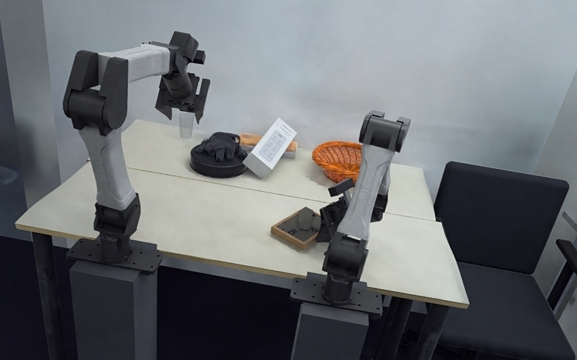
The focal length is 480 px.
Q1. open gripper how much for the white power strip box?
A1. 0.10 meters

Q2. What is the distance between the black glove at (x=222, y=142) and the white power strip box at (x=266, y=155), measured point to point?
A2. 0.18 meters

